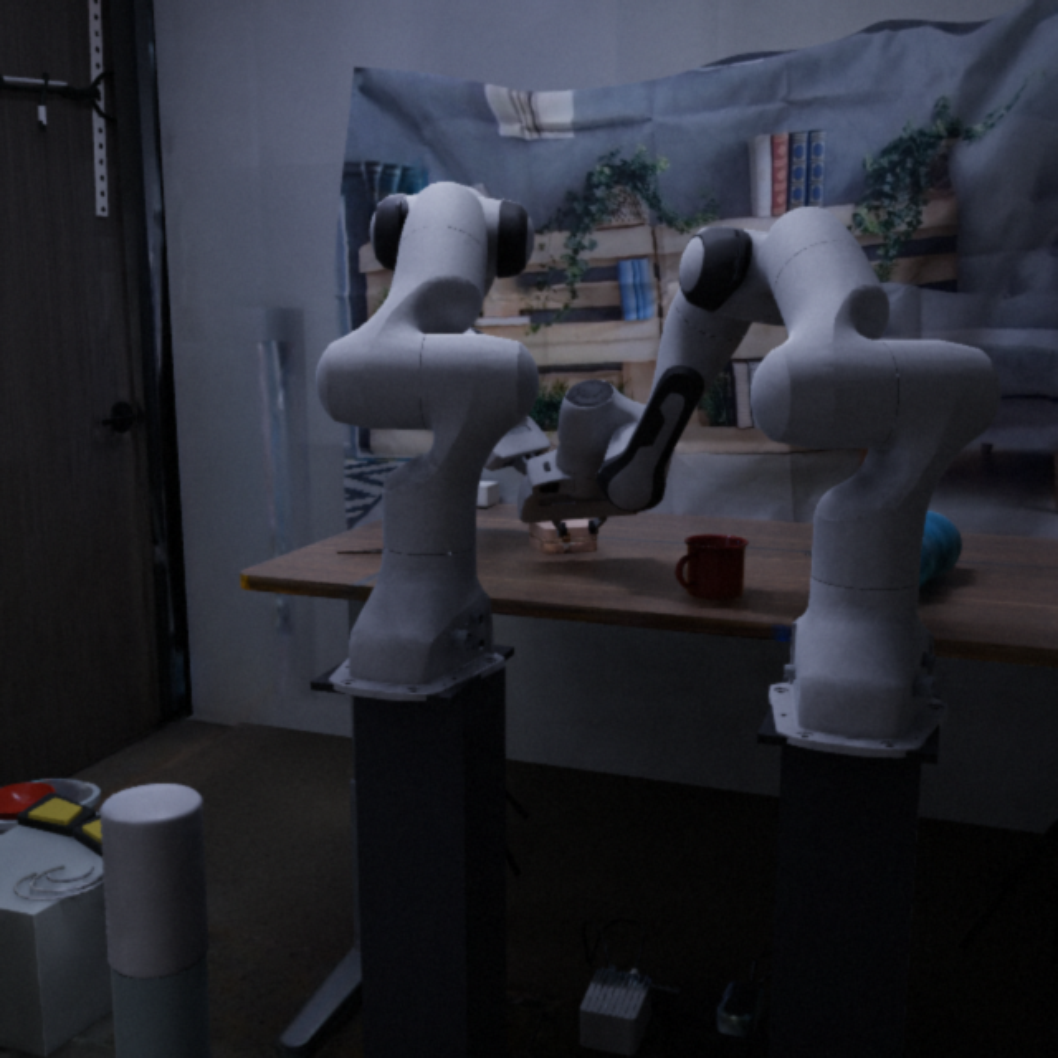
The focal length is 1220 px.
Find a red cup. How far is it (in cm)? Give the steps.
Position in the image: (718, 556)
Endpoints: (677, 563), (743, 569)
Span in pixels = √((743 - 677)² + (569 - 563)²) = 66 px
Physical span ≈ 9.9 cm
Distance from the camera = focal length × physical span / span in pixels = 1220 × 9.9 / 66 = 183.0 cm
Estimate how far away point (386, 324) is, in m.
1.393
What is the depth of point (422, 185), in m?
2.478
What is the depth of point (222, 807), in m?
3.147
